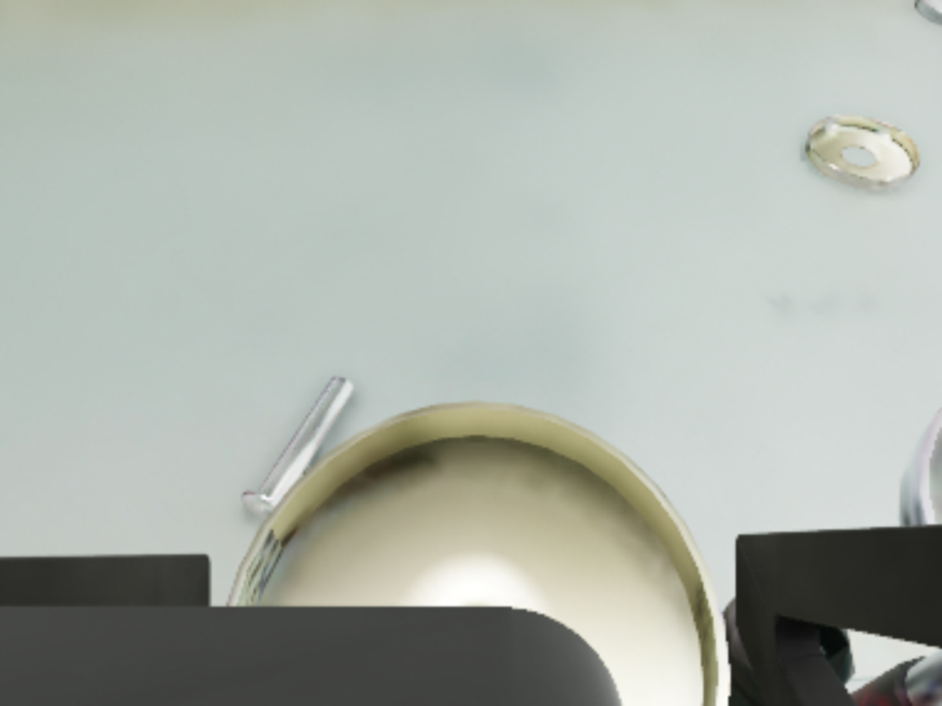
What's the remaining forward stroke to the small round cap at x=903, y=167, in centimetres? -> 33.5cm more.
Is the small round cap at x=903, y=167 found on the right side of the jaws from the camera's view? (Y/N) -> Y
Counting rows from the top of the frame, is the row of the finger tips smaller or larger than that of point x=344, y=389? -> The row number is larger for the finger tips.
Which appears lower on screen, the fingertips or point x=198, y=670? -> In the picture, point x=198, y=670 appears lower than the fingertips.
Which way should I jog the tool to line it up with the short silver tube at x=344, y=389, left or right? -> Left for the short silver tube at x=344, y=389.
